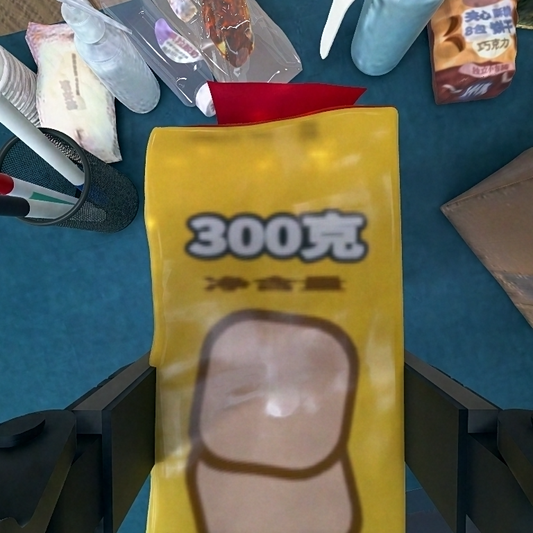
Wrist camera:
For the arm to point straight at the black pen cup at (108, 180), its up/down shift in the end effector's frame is 5 in up.
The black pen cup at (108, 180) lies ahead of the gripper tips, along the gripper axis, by 8 in.
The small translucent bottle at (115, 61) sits 10 in from the camera.
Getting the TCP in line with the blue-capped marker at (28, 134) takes 8 in to the left and 6 in up.
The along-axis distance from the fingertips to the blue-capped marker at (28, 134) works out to 6 in.
